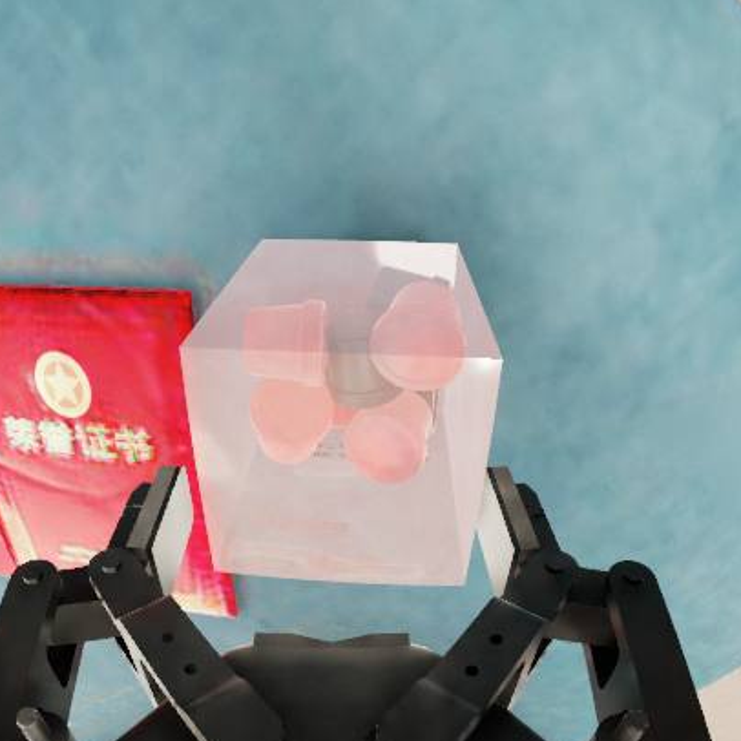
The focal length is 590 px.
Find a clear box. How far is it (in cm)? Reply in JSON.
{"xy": [281, 382], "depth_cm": 15.1}
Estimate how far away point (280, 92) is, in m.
0.220
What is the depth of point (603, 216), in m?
0.230
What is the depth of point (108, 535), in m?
0.324
